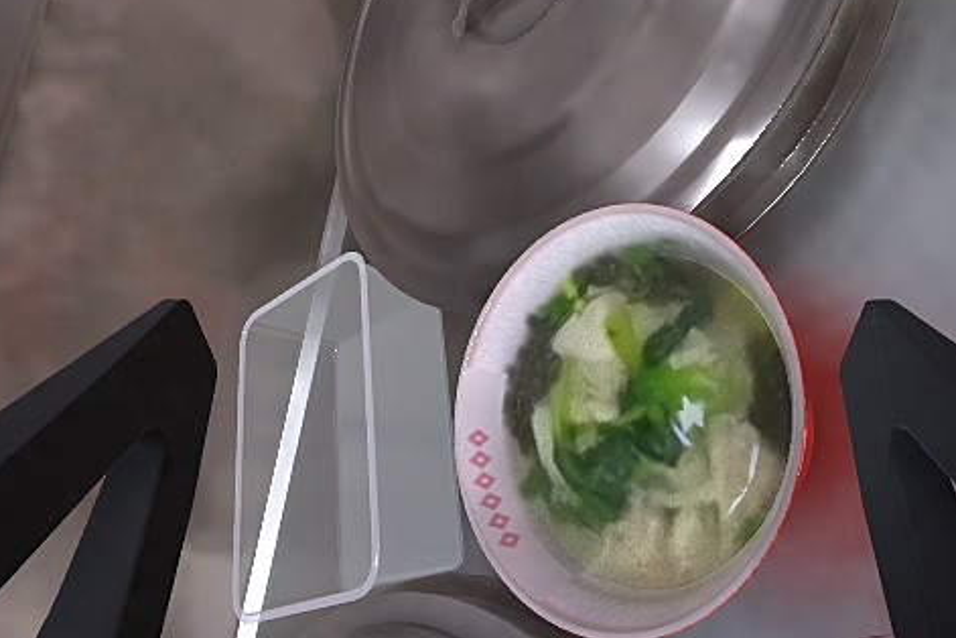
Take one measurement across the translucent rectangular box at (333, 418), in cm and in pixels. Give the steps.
Actual size ≈ 21.7 cm
Edge pixels: (320, 268), (350, 601)
Apparent size = √((350 − 320)² + (601 − 268)²) = 334 px
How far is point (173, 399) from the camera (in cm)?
8.9
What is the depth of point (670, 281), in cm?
34.8
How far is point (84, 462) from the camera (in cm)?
7.2
